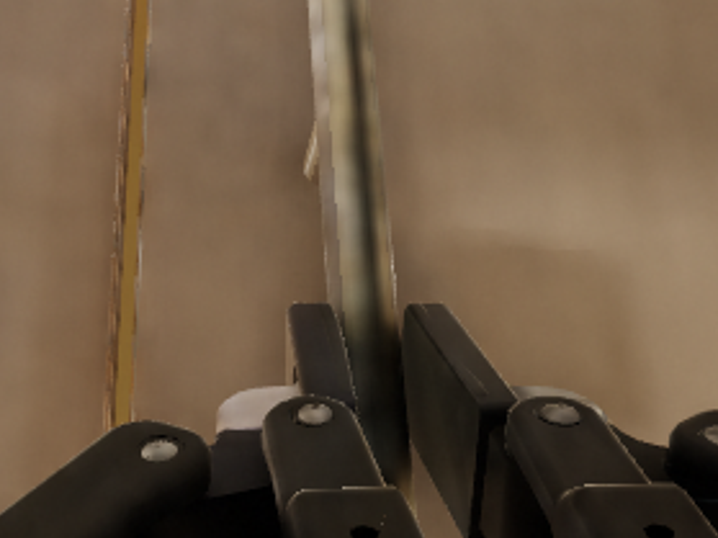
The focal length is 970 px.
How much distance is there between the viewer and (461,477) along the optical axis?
0.460 feet

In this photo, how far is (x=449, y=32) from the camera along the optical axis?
236 mm

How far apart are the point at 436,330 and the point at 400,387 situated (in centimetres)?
1.4

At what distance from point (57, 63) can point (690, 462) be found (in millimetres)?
164

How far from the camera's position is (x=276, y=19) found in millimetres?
228

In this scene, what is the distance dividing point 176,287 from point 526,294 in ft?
0.243

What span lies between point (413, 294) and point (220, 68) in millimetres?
68

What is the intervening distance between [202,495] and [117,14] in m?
0.152

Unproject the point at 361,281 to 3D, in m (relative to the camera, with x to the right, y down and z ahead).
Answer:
(0.000, 0.002, 0.166)

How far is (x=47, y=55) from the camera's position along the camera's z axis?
0.221 m

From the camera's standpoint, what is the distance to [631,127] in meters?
0.235

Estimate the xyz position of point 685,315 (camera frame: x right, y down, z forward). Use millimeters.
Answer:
(69, 10, 218)

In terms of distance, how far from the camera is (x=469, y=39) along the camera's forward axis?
0.776 ft

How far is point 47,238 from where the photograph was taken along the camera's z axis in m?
0.203

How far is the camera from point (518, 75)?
0.770 feet

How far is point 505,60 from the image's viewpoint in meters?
0.236

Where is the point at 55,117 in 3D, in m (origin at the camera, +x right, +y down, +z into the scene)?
(-0.070, -0.035, 0.215)
